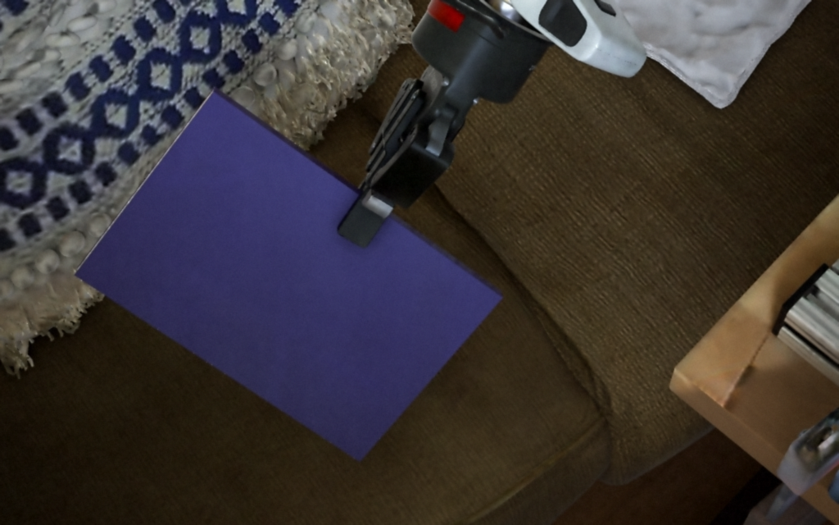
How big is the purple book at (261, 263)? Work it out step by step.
True size: about 23.0 cm
Edges: (143, 179), (428, 382)
Size in pixels = sqrt((428 - 143)^2 + (382 - 179)^2) = 350 px
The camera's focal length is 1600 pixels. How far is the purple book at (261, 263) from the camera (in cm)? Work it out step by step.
Distance from the camera = focal length * true size / size in pixels = 1600 * 23.0 / 350 = 105.1 cm
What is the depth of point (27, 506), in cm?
114.9
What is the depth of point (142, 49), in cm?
115.5
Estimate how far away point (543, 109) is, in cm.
128.8
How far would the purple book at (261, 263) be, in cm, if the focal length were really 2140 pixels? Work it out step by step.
Distance from the camera = focal length * true size / size in pixels = 2140 * 23.0 / 350 = 140.6 cm
